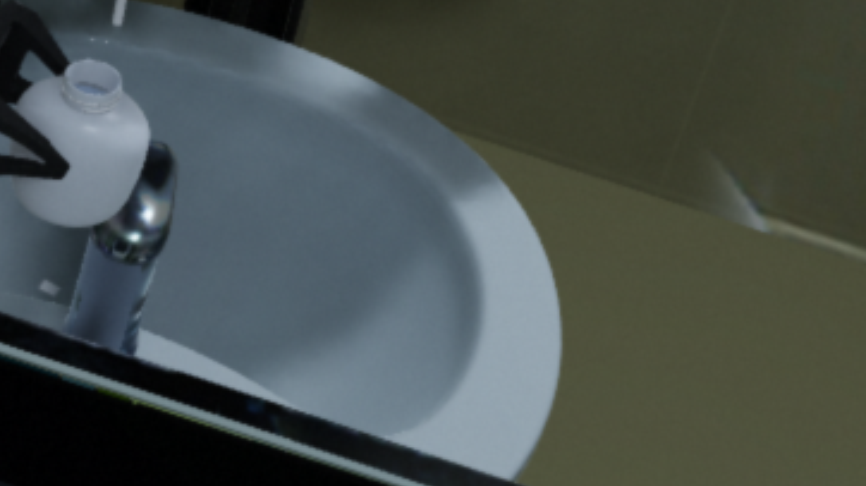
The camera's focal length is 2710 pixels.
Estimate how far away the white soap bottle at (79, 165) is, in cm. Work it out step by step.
Actual size ≈ 10.4 cm
Opposite edges: (75, 226), (87, 60)
Size in the image = sqrt((87 - 75)^2 + (226 - 60)^2) = 166 px
Depth = focal length * actual size / size in the image = 2710 * 10.4 / 166 = 169.8 cm
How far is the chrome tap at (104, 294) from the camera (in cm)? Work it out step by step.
Actual size ≈ 4.7 cm
Opposite edges: (76, 286), (145, 307)
Size in the image = sqrt((145 - 76)^2 + (307 - 286)^2) = 72 px
Depth = focal length * actual size / size in the image = 2710 * 4.7 / 72 = 176.9 cm
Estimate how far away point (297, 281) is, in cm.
205.0
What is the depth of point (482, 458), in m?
1.79
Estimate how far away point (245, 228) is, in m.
2.07
